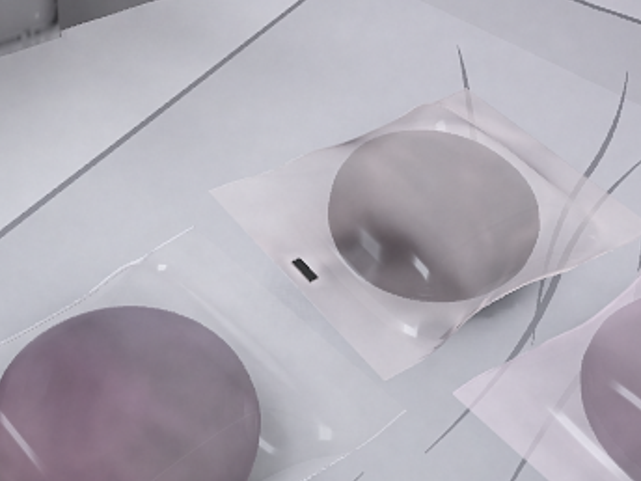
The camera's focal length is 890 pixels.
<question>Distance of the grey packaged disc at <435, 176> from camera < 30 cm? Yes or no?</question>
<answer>Yes</answer>
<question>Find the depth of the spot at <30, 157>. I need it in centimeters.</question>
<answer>21.3 cm</answer>
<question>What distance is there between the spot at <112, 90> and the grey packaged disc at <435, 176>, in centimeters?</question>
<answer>9.5 cm</answer>
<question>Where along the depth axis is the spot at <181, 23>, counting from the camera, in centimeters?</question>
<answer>26.4 cm</answer>
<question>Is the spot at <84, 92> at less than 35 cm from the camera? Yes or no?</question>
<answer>Yes</answer>
